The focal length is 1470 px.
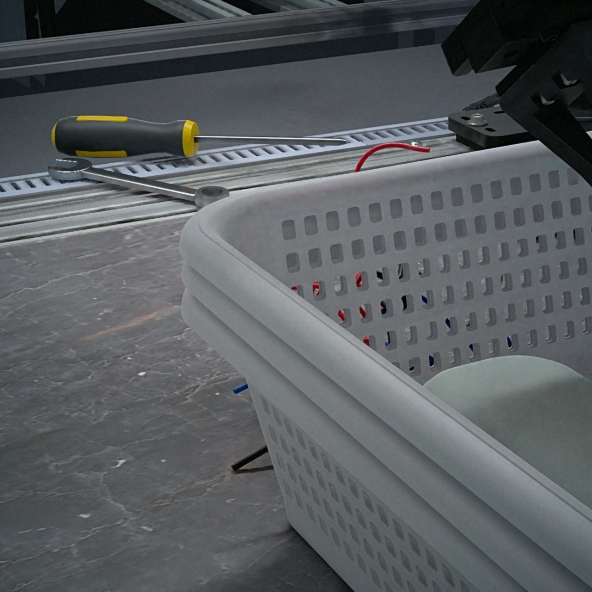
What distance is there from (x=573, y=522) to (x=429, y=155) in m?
0.769

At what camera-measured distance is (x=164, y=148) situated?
3.583 feet

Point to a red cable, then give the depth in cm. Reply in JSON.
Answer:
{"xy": [377, 148], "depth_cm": 74.8}

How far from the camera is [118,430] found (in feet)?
2.321

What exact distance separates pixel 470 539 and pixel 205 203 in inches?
24.57

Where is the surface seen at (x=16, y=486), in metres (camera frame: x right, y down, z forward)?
(-0.125, 0.086, 0.659)

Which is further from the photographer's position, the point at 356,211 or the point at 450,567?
the point at 356,211

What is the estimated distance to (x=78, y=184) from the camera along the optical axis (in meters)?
1.053

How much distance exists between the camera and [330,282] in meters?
0.627

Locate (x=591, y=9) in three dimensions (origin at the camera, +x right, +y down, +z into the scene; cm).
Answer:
(11.3, -11.0, 56.2)

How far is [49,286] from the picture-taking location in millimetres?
879

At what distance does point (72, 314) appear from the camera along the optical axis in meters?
0.839

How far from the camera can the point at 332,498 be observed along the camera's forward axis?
554 mm

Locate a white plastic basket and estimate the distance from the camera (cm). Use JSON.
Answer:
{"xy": [292, 399], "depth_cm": 50.3}

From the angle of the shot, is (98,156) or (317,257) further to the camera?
(98,156)

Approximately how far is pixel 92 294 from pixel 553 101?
36.0 centimetres

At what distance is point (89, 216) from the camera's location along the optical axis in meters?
0.998

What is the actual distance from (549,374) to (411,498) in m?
0.156

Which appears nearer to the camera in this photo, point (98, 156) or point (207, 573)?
point (207, 573)

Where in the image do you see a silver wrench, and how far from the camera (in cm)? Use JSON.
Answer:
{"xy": [76, 168], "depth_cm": 106.2}
